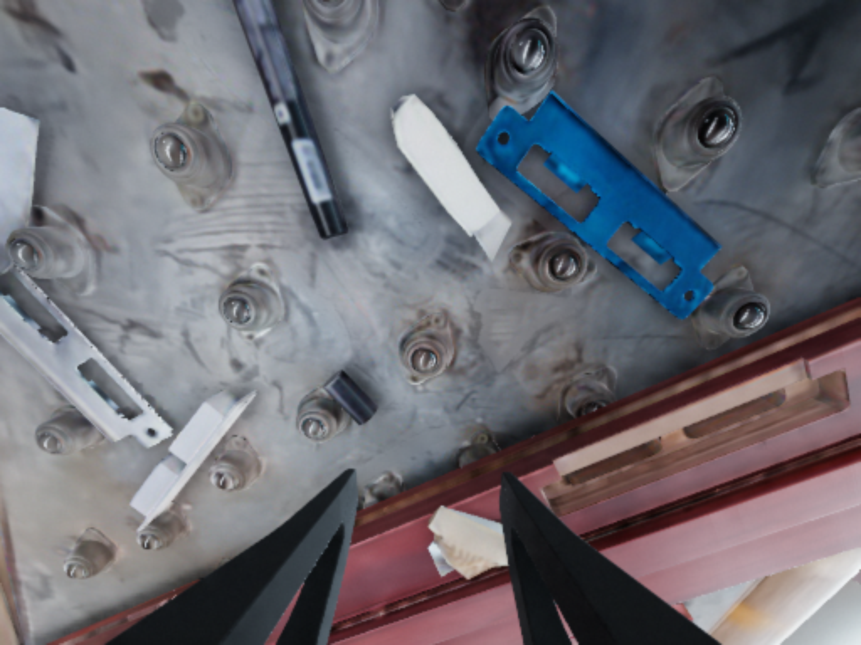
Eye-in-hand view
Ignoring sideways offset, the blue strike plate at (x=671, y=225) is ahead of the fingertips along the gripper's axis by 0.076 m.
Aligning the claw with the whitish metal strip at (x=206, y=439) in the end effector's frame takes 0.132 m to the left and 0.034 m down.
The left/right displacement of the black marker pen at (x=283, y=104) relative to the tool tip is 0.061 m to the left.
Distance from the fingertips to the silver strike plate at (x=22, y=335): 0.245 m.
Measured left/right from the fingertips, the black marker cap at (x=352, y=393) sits 0.045 m to the left.
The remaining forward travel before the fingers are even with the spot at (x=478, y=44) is 0.077 m.
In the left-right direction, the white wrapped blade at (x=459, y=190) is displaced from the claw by 0.014 m to the right.
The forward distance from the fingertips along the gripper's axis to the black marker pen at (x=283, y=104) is 0.061 m.
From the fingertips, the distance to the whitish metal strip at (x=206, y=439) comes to 0.152 m.
